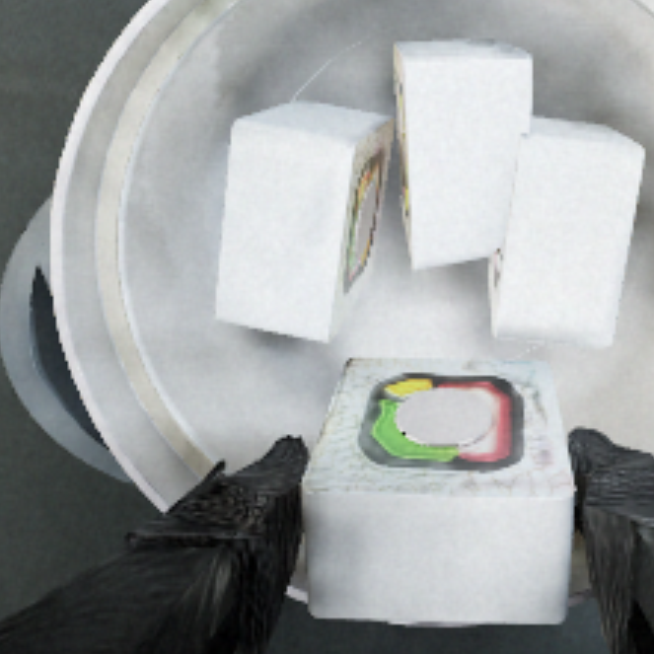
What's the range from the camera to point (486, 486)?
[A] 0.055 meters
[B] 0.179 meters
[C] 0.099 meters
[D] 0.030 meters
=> C
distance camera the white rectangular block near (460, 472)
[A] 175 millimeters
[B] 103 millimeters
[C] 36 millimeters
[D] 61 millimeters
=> B
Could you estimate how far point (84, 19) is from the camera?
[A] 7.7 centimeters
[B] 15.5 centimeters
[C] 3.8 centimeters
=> B
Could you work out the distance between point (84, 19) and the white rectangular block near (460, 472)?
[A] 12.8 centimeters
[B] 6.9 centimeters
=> A
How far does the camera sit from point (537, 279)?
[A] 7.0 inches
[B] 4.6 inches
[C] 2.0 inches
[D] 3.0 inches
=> B
